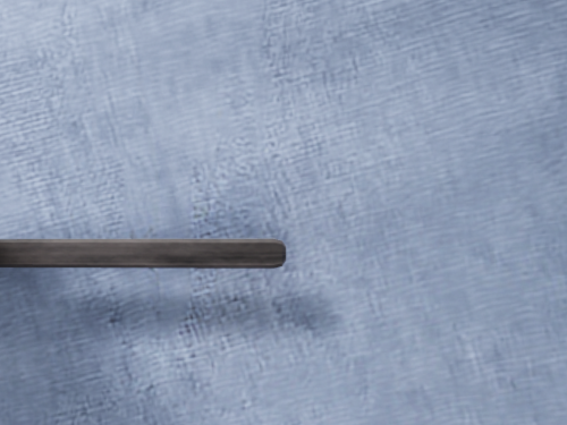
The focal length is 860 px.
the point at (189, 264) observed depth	0.18 metres
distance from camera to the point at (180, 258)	0.18 metres
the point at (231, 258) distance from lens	0.18 metres
